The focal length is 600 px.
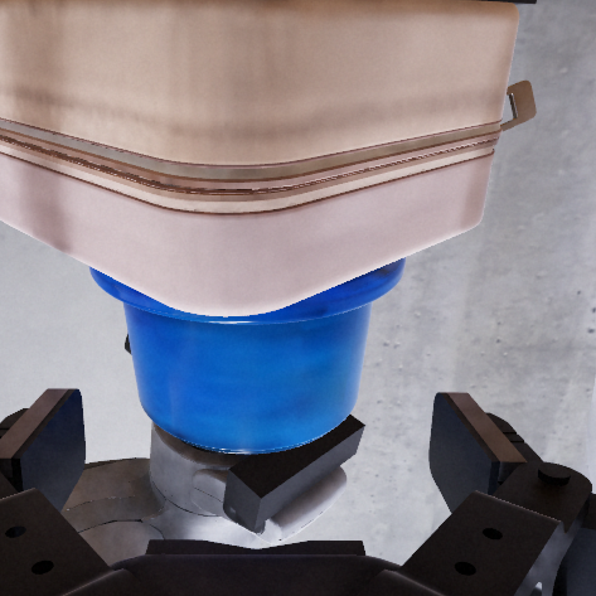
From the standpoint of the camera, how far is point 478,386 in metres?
0.935

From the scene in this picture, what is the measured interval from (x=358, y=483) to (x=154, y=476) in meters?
0.657

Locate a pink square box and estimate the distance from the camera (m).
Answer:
[114, 137], 0.101 m

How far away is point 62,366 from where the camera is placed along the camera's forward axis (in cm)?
81.4

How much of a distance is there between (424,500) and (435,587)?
1.022 meters

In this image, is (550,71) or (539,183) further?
(539,183)

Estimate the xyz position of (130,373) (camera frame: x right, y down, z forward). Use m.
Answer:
(-0.237, 0.108, 0.835)

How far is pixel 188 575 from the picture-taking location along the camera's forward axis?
0.250 ft

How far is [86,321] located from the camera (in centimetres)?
79.4

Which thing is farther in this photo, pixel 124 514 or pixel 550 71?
pixel 550 71

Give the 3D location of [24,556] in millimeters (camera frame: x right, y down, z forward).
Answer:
(-33, 31, 69)

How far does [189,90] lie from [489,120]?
0.255 feet

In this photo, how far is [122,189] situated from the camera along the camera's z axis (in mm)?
103

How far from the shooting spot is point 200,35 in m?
0.084

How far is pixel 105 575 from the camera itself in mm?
67

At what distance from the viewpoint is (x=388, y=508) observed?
1.014 metres

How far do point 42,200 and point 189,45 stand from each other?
0.188 feet

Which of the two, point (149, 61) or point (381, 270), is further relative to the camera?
point (381, 270)
